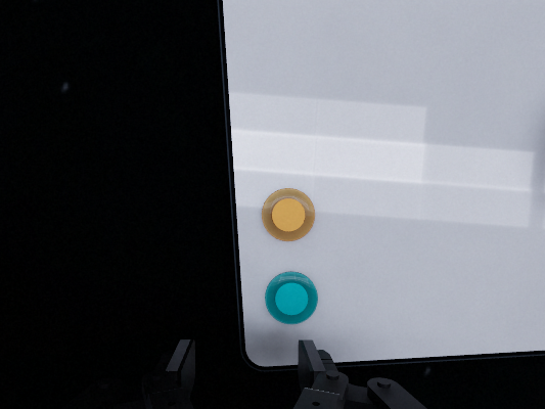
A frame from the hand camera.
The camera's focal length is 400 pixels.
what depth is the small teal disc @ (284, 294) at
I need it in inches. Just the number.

8.8

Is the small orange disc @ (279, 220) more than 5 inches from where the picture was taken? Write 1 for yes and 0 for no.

1

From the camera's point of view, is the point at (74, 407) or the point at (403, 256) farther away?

point at (403, 256)

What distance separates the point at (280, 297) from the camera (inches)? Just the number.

8.8

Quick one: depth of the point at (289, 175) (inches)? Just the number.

8.9

